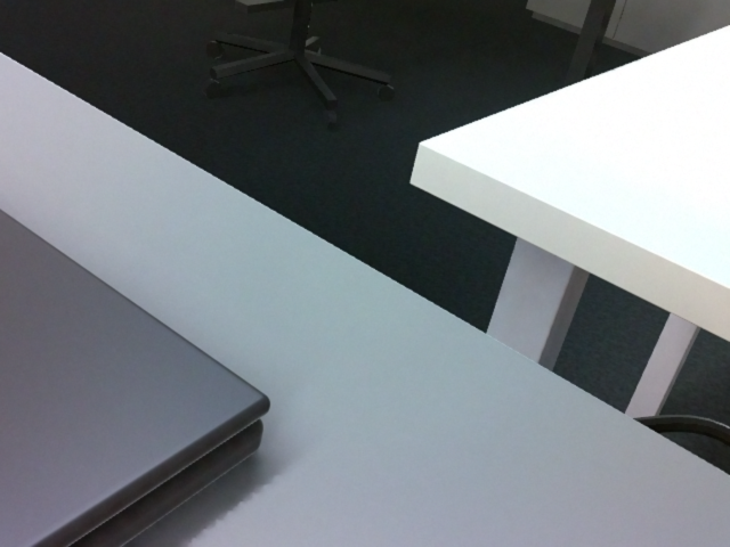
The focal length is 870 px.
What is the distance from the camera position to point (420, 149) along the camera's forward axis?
24.49 inches

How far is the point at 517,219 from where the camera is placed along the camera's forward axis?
59.3cm

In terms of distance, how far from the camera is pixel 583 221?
56.3cm

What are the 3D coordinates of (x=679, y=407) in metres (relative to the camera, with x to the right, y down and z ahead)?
(0.619, 0.264, 1.709)

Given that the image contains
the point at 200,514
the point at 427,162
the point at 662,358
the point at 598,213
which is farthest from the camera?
the point at 662,358

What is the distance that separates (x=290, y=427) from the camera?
235mm

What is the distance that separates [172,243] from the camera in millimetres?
299

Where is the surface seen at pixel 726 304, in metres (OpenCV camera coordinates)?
(0.218, 0.019, 0.525)

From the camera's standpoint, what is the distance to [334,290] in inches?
11.64

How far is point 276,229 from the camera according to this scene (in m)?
0.32

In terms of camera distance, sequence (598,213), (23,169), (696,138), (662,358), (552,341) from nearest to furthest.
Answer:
(23,169) < (598,213) < (552,341) < (696,138) < (662,358)

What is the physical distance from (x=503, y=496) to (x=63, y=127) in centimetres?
23.5

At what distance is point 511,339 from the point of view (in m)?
0.70

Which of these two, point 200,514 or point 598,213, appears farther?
point 598,213

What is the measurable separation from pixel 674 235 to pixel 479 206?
0.13 meters

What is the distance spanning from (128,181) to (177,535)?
0.17 meters

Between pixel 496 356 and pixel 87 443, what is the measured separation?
0.14 metres

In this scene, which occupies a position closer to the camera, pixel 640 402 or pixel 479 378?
pixel 479 378

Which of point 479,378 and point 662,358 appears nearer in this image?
point 479,378

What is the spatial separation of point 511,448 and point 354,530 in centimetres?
5.9

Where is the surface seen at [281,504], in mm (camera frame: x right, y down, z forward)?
(-20, 56, 212)

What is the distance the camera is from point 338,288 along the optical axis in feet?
0.97

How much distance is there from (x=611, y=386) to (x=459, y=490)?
157.6 centimetres
